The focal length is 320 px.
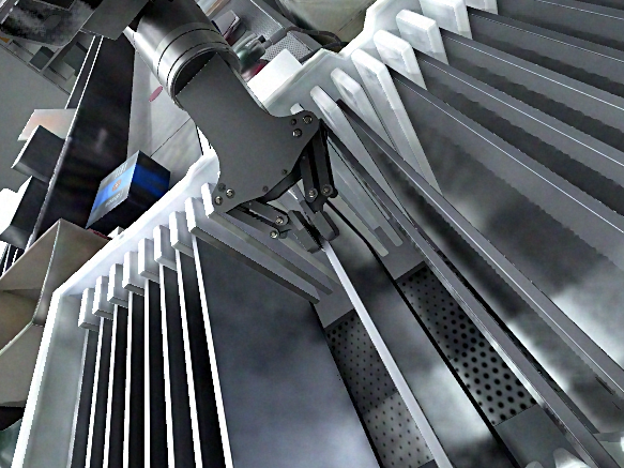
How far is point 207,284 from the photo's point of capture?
27.8cm

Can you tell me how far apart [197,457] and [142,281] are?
185 mm

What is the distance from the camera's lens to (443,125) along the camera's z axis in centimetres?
23.2

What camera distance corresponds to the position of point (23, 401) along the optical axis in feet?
1.592

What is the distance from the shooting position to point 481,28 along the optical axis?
244 millimetres

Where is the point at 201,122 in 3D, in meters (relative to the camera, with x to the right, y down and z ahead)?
(-0.075, -0.075, 0.220)

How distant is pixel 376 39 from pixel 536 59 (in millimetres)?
119

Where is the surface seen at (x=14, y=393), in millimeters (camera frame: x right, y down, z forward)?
(-434, 232, 465)

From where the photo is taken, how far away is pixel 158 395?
0.250m

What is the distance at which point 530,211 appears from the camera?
201 millimetres

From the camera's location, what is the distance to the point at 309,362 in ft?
1.105

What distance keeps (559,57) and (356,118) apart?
0.130 m

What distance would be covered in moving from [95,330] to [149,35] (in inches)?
11.09

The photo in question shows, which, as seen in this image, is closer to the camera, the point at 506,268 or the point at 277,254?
the point at 506,268

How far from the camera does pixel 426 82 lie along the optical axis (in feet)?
0.889

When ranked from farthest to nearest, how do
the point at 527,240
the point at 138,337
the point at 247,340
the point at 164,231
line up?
the point at 164,231 → the point at 138,337 → the point at 247,340 → the point at 527,240

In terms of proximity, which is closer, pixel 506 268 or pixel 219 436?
pixel 506 268
